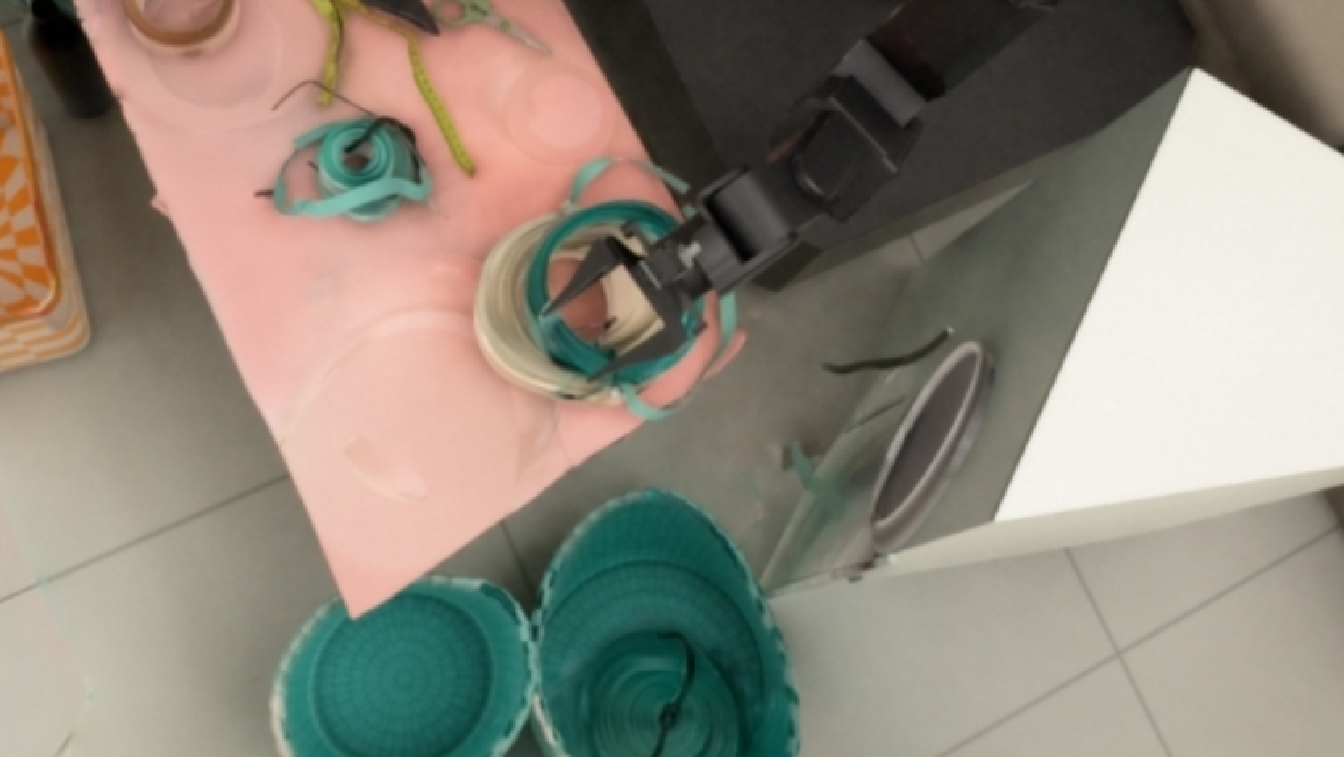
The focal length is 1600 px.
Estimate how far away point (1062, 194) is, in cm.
149.7
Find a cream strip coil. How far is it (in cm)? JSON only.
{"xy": [505, 349], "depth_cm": 147.5}
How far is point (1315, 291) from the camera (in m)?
1.295
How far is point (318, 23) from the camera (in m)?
1.592
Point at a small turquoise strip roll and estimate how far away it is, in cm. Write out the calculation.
Position in the image: (333, 179)
Edge pixels: (315, 169), (401, 122)
Size in the image = sqrt((401 - 315)^2 + (169 - 122)^2) = 98 px
Real size ≈ 9.3 cm
Distance = focal length * real size / size in the image = 1600 * 9.3 / 98 = 151.8 cm
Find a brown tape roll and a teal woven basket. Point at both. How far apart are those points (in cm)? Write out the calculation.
Brown tape roll: pixel (191, 39), depth ≈ 150.9 cm
Teal woven basket: pixel (354, 725), depth ≈ 169.5 cm
Gap across the image ≈ 71.6 cm
Depth gap = 169.5 - 150.9 = 18.6 cm
Distance = sqrt(gap across the image^2 + depth gap^2) = sqrt(71.6^2 + 18.6^2) = 74.0 cm
